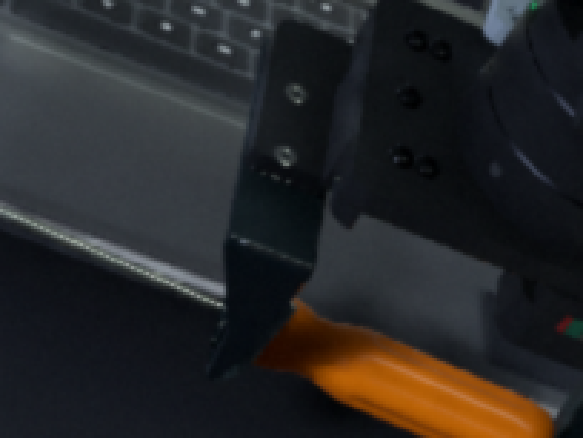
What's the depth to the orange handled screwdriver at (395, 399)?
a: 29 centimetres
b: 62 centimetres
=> b: 62 centimetres
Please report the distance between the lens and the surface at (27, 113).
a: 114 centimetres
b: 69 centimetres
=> b: 69 centimetres
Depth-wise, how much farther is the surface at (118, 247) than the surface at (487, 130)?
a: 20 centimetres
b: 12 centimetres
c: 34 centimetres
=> b: 12 centimetres
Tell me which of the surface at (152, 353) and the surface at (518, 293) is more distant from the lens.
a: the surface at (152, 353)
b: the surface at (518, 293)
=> a: the surface at (152, 353)
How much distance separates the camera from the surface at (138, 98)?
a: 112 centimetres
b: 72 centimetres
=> b: 72 centimetres
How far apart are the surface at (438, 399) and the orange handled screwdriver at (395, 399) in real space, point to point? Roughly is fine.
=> 1 centimetre
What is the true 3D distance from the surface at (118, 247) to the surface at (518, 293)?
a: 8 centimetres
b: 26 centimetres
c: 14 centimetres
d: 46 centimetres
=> c: 14 centimetres
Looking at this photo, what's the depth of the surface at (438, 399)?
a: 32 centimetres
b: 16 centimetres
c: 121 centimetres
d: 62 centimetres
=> d: 62 centimetres
